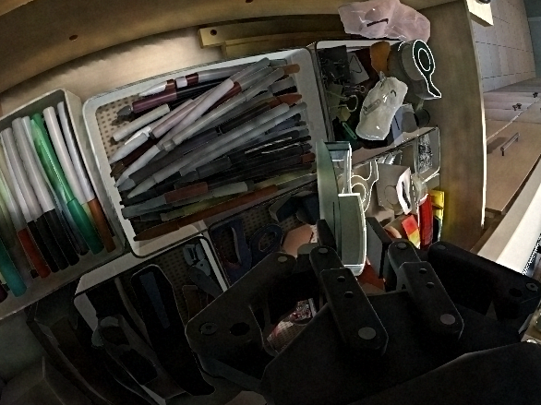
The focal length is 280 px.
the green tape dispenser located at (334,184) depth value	13 centimetres
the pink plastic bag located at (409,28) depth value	29 centimetres
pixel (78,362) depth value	20 centimetres
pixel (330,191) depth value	14 centimetres
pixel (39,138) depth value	18 centimetres
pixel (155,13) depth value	18 centimetres
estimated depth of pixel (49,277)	22 centimetres
